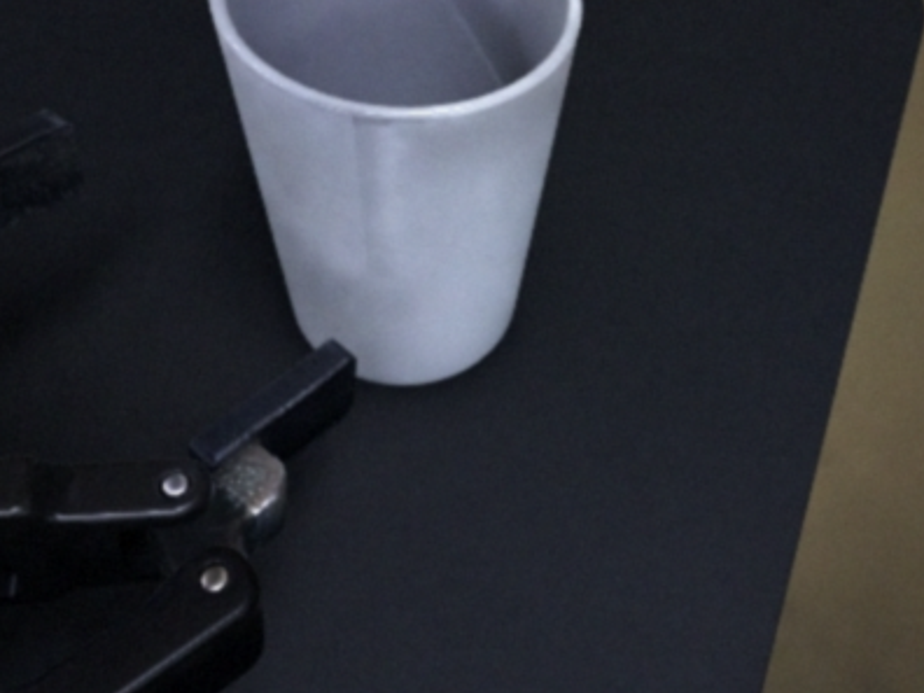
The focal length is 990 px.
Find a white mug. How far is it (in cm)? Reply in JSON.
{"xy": [453, 22], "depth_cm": 28.1}
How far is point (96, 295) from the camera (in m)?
0.312
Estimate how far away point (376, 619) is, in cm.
26.6
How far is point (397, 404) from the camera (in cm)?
30.4
